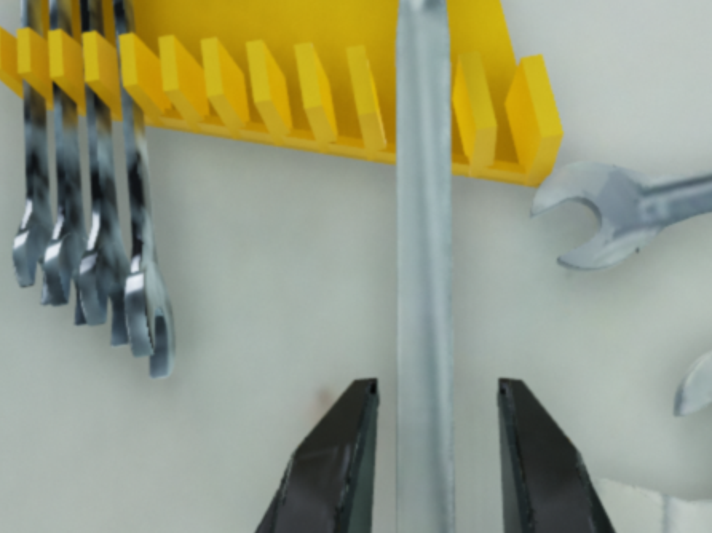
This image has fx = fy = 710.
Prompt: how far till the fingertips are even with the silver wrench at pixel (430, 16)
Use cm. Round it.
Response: 4 centimetres

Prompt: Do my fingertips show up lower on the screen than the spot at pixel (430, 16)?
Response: Yes

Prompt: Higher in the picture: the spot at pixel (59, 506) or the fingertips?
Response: The fingertips

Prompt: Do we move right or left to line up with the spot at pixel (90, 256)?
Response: Left

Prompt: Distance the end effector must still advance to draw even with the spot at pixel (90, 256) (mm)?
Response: 20 millimetres

